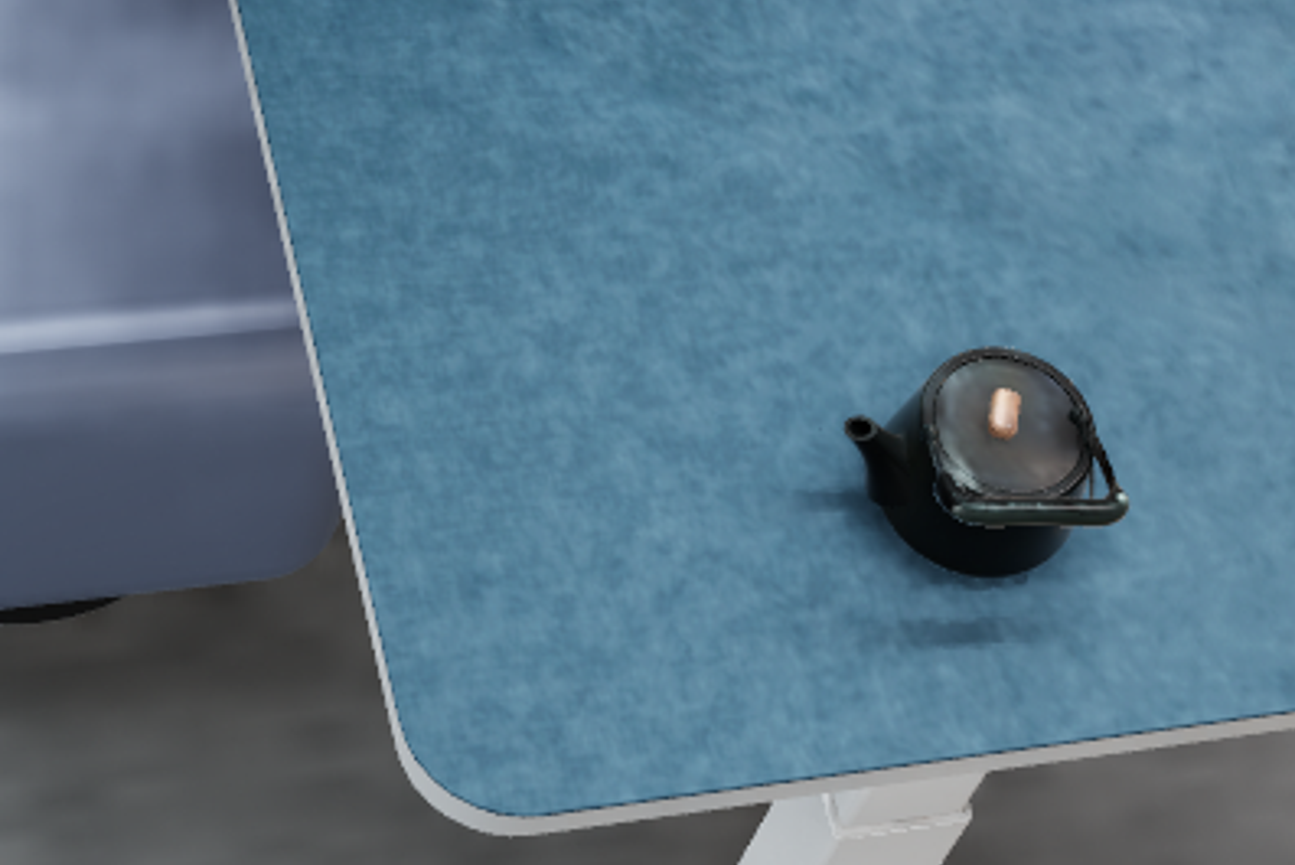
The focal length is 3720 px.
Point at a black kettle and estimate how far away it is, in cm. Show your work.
Location: (960, 517)
Endpoints: (891, 522), (1088, 408)
Apparent span = sqrt((1088 - 891)**2 + (522 - 408)**2) = 228 px
True span ~ 9.8 cm
Depth = focal length * true span / apparent span = 3720 * 9.8 / 228 = 159.9 cm
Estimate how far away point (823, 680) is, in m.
1.56
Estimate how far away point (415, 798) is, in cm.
229.0
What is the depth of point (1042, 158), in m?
1.73
